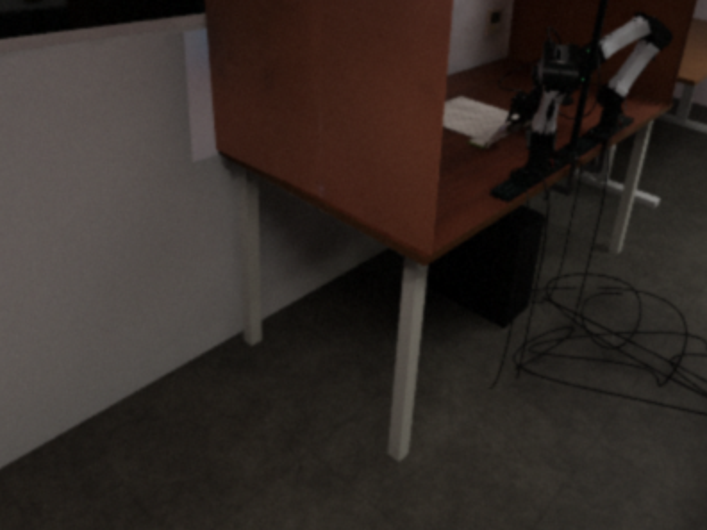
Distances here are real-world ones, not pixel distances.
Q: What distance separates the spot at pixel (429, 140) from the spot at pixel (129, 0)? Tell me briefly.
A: About 0.87 metres.
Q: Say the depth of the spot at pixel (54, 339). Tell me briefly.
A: About 1.87 metres.
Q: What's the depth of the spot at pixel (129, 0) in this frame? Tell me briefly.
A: The depth is 1.59 metres.
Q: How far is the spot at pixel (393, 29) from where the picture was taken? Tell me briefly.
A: That's 1.27 metres.
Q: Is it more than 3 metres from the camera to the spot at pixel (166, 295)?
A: no
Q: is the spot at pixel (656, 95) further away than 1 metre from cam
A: yes
